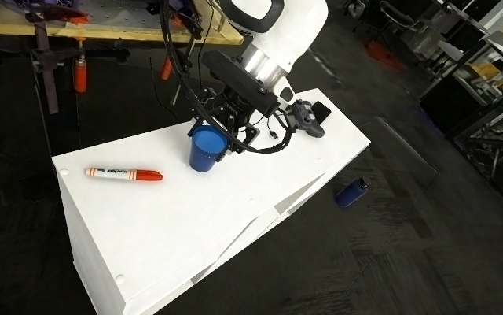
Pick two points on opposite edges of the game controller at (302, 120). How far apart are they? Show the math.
True size ≈ 7.3 cm
Edges: (294, 125), (314, 115)
Size in pixels = sqrt((314 - 294)^2 + (125 - 115)^2) = 22 px
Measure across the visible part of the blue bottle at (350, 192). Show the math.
True size ≈ 24.3 cm
Edges: (337, 203), (370, 178)
Size in pixels = sqrt((370 - 337)^2 + (203 - 178)^2) = 41 px
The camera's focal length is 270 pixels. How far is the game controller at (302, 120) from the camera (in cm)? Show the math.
Depth = focal length * true size / size in pixels = 270 * 7.3 / 22 = 89.6 cm
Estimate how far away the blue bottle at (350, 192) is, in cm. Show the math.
Depth = focal length * true size / size in pixels = 270 * 24.3 / 41 = 160.0 cm
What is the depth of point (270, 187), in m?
0.680
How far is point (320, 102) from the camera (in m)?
1.014
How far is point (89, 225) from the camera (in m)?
0.465
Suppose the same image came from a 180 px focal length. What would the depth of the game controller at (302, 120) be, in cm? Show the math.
Depth = focal length * true size / size in pixels = 180 * 7.3 / 22 = 59.7 cm
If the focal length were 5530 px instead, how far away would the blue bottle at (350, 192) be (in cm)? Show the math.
Depth = focal length * true size / size in pixels = 5530 * 24.3 / 41 = 3277.5 cm
